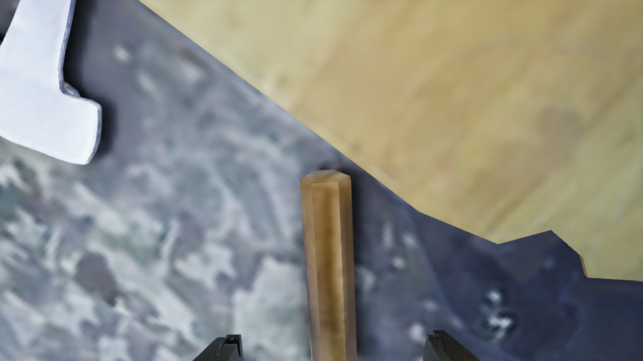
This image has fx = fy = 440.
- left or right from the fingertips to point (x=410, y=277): right
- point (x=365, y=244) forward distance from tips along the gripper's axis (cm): 2
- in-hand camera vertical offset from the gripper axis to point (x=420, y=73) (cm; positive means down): -6
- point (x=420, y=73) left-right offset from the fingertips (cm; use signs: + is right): +2
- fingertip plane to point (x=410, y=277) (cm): 2
